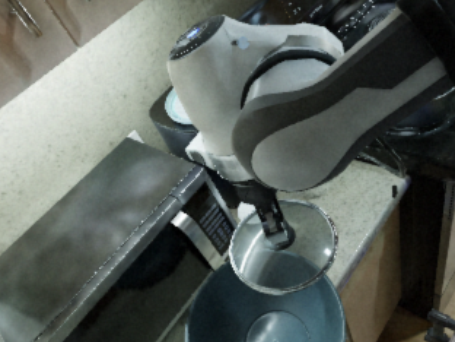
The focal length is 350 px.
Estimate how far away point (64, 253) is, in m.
0.71
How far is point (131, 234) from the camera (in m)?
0.67
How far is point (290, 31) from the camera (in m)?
0.33
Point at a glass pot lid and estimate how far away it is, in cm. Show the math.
Location: (309, 234)
Edges: (232, 267), (335, 227)
Apparent size = √((335 − 232)² + (267 − 227)²) = 110 px
Real size ≈ 18.6 cm
Depth = focal length × real size / apparent size = 350 × 18.6 / 110 = 59.2 cm
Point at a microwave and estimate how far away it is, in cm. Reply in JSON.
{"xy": [114, 228], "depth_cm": 70.0}
